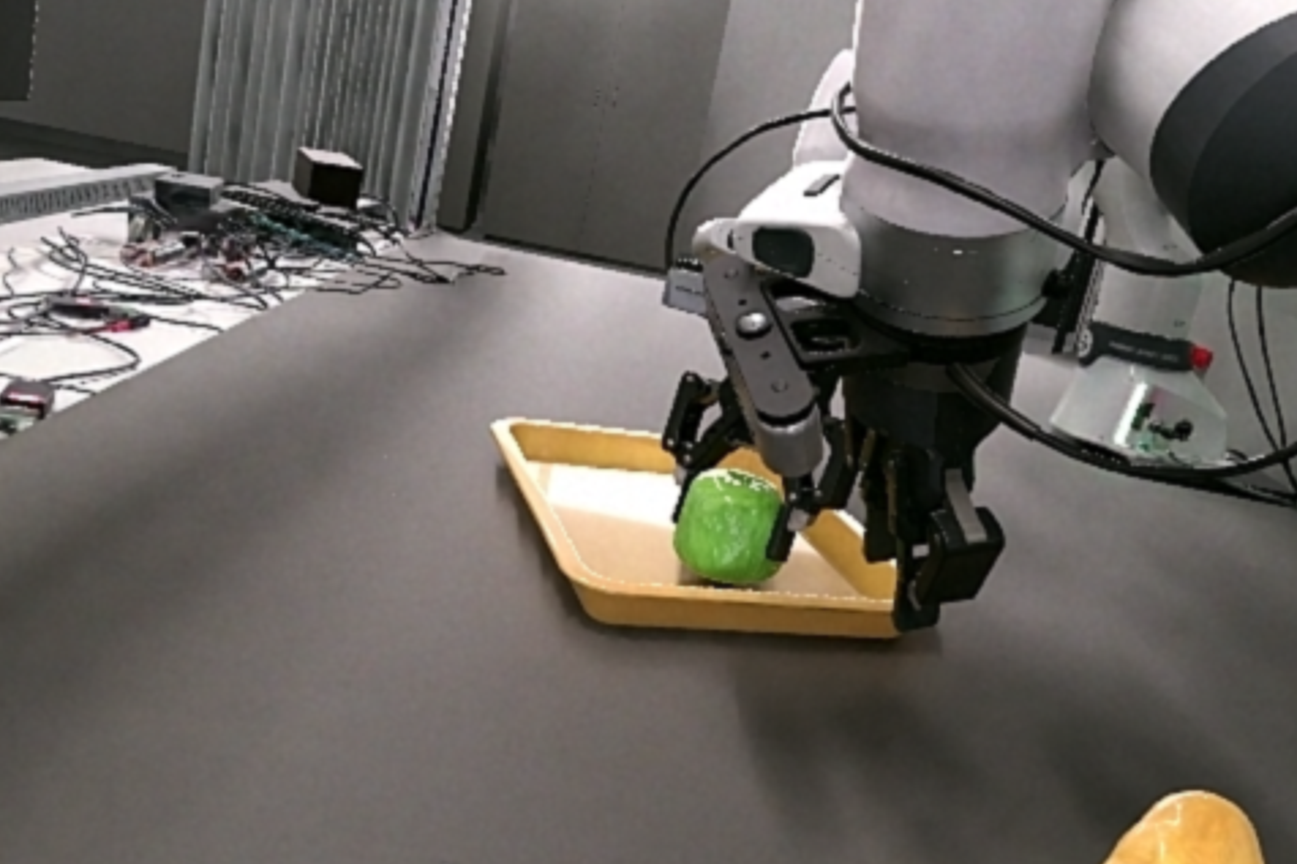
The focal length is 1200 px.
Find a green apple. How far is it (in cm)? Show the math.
Pixel: (712, 538)
Edges: (727, 468), (727, 582)
Size in the image = 582 - 468 = 114 px
True size ≈ 7.7 cm
Depth = focal length × true size / size in the image = 1200 × 7.7 / 114 = 81.1 cm
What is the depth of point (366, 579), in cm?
73.7
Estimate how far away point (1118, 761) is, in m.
0.695
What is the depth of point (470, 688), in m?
0.635
